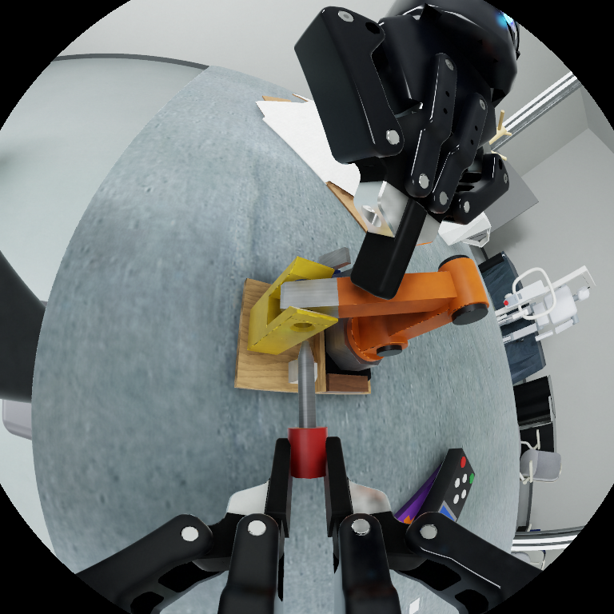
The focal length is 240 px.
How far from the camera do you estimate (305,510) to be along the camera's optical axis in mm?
120

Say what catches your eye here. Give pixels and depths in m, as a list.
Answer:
- red cylinder [314,460]: 0.078 m
- manual [406,516]: 0.144 m

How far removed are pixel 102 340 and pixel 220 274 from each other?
0.290ft

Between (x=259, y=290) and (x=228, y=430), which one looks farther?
(x=259, y=290)

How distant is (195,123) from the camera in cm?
20.5

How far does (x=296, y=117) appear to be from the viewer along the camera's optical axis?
276 mm

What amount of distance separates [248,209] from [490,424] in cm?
45.6

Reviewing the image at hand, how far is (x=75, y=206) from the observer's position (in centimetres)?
80.2

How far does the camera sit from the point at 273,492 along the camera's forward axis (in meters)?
0.061

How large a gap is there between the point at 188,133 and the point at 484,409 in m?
0.540

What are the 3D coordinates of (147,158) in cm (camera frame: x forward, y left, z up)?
(15.7, 14.3, 13.3)

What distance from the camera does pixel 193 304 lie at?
141 mm

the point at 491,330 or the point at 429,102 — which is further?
the point at 491,330

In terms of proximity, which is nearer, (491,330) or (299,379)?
(299,379)

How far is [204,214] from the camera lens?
16.9 centimetres

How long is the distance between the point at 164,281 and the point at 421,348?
25.0 cm

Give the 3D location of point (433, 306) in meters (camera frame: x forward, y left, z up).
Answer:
(0.104, -0.059, 0.000)

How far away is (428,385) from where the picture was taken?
0.229 m
